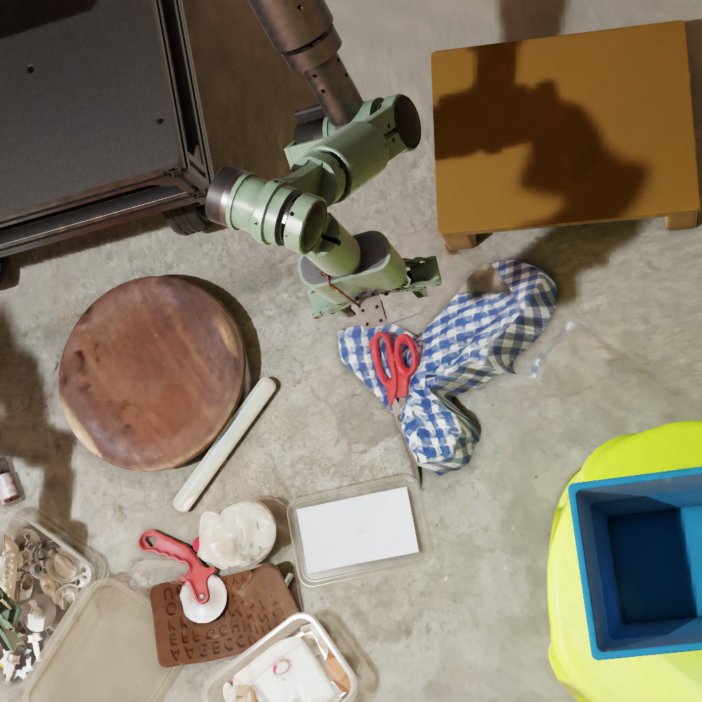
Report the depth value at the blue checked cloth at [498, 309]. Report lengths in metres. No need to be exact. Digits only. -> 1.7
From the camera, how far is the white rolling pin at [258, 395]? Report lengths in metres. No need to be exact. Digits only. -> 1.8
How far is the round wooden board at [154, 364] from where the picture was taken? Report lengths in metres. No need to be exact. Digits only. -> 1.8
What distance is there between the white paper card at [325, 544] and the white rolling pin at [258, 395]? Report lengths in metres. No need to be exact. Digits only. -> 0.2
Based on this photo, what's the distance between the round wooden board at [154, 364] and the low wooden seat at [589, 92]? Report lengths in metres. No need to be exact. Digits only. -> 0.7
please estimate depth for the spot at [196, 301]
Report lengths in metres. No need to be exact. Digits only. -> 1.8
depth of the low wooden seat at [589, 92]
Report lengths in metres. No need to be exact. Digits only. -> 1.7
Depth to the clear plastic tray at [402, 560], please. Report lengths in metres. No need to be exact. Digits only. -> 1.7
